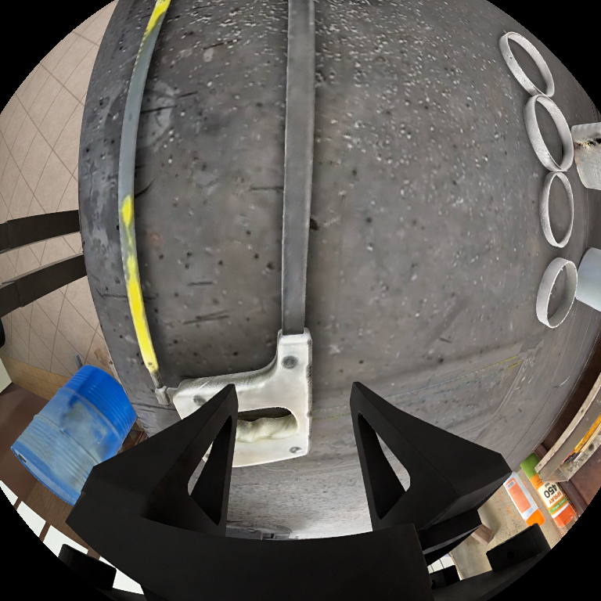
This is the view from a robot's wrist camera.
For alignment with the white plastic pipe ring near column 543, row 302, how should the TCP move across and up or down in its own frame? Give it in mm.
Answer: 244 mm to the right and 22 mm up.
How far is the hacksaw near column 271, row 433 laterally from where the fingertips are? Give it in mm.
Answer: 18 mm to the left.
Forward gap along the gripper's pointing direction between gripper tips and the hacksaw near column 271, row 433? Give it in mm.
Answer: 38 mm.
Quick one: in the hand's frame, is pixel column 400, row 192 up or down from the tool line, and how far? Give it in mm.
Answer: 94 mm up.
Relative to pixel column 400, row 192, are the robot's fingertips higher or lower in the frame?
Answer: Lower.
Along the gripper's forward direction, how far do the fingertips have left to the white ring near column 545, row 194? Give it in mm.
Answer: 52 mm.
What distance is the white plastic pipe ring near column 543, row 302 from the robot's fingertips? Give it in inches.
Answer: 9.8 in.
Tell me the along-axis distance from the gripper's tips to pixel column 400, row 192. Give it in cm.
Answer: 6.1 cm.
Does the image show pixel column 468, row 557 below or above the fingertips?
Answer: Below.
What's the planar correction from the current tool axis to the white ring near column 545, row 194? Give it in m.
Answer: 0.222 m to the right and 0.123 m up.
